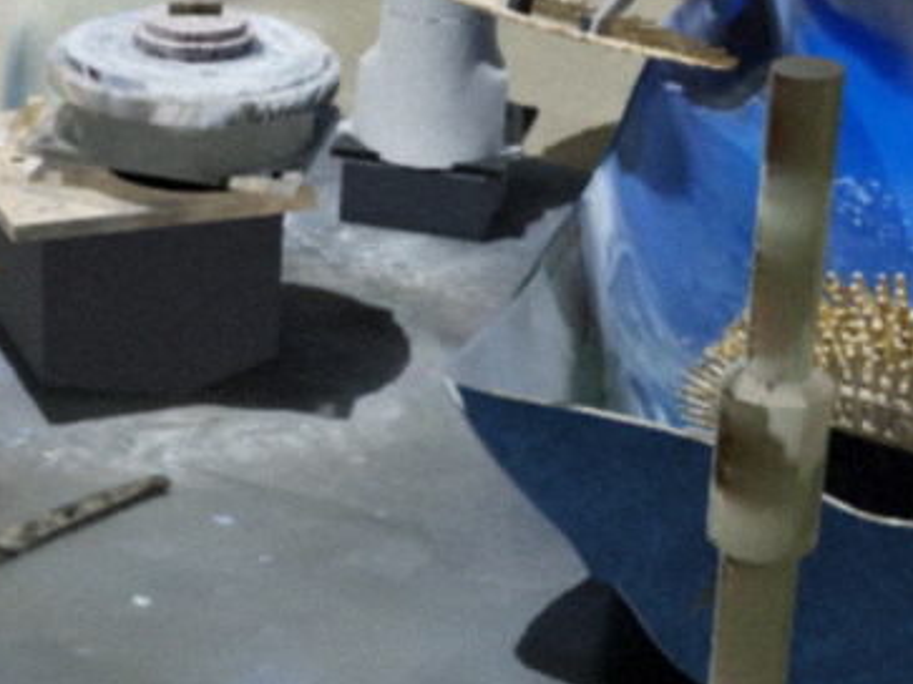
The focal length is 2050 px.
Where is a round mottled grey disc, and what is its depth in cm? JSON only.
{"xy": [202, 96], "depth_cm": 155.0}
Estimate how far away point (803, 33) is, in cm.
185.4
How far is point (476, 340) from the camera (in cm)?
133.1
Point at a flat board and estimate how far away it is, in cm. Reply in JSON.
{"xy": [106, 204], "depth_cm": 159.1}
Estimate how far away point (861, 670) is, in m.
1.23
